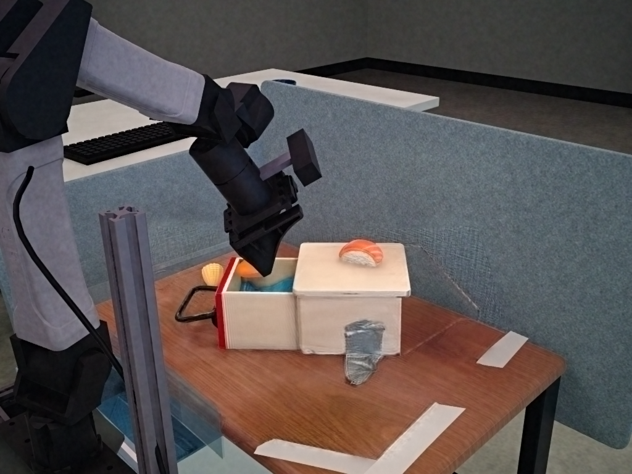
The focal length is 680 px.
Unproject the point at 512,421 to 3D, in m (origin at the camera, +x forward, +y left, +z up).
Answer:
(1.787, -0.515, -0.482)

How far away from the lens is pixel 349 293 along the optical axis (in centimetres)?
85.8

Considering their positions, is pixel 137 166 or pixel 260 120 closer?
pixel 260 120

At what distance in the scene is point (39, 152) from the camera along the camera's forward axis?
0.566 meters

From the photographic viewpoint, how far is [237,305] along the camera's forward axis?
0.894m

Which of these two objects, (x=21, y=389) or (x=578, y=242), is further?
(x=578, y=242)

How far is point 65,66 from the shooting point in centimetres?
55.8

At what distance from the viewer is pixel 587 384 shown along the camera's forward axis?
897 mm

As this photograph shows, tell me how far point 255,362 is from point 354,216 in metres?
0.329

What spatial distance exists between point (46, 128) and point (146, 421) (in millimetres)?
267

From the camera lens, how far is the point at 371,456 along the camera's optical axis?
2.393 ft

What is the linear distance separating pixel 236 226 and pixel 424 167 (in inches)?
11.71

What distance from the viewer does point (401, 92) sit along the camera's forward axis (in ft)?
6.928

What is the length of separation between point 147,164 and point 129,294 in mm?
857

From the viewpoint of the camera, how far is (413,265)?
1053mm

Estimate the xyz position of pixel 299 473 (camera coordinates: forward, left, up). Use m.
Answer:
(0.709, 0.018, -0.246)

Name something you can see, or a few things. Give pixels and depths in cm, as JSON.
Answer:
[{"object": "computer keyboard", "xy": [150, 134], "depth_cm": 164.2}, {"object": "wooden drawer box", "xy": [348, 293], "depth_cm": 85.8}]
